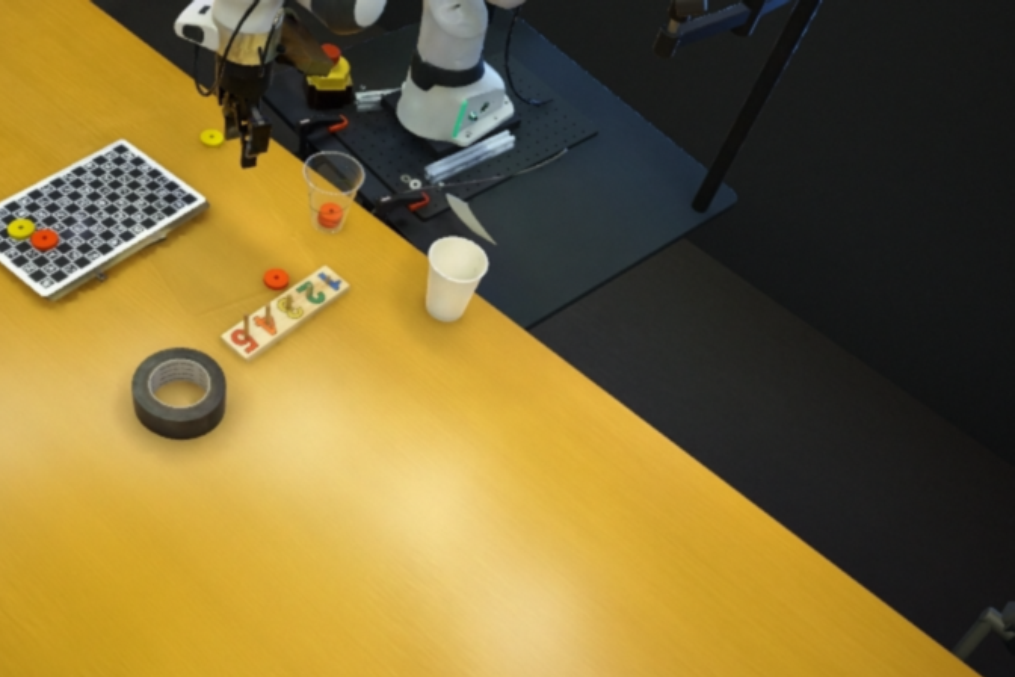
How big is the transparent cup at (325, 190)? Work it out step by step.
Real size: about 12.0 cm
Edge pixels: (311, 222), (343, 152)
Size in pixels = sqrt((343 - 311)^2 + (222 - 152)^2) = 77 px
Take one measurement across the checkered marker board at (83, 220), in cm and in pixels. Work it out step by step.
Real size: about 29.6 cm
Edge pixels: (3, 264), (171, 174)
Size in pixels = sqrt((171 - 3)^2 + (264 - 174)^2) = 191 px
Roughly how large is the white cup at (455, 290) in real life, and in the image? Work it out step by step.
Real size: about 12.6 cm
Edge pixels: (454, 320), (459, 237)
Size in pixels = sqrt((459 - 454)^2 + (320 - 237)^2) = 83 px
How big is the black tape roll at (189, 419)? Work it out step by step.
Real size: about 11.9 cm
Edge pixels: (131, 393), (226, 393)
Size in pixels = 226 - 131 = 95 px
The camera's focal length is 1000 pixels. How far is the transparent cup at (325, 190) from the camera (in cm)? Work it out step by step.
Depth = focal length * real size / size in pixels = 1000 * 12.0 / 77 = 155.8 cm
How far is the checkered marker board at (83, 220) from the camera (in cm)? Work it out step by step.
Depth = focal length * real size / size in pixels = 1000 * 29.6 / 191 = 155.0 cm
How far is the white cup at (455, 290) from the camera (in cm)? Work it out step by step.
Depth = focal length * real size / size in pixels = 1000 * 12.6 / 83 = 151.8 cm
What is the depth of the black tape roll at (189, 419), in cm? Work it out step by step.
Depth = focal length * real size / size in pixels = 1000 * 11.9 / 95 = 125.3 cm
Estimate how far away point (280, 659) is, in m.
1.160
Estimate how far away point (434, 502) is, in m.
1.324
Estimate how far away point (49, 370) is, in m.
1.339
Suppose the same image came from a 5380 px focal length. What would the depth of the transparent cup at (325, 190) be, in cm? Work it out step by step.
Depth = focal length * real size / size in pixels = 5380 * 12.0 / 77 = 838.4 cm
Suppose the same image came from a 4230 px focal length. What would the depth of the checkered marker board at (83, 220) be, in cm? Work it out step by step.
Depth = focal length * real size / size in pixels = 4230 * 29.6 / 191 = 655.5 cm
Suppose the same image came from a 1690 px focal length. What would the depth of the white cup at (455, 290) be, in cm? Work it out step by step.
Depth = focal length * real size / size in pixels = 1690 * 12.6 / 83 = 256.6 cm
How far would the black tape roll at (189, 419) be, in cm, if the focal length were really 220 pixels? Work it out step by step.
Depth = focal length * real size / size in pixels = 220 * 11.9 / 95 = 27.6 cm
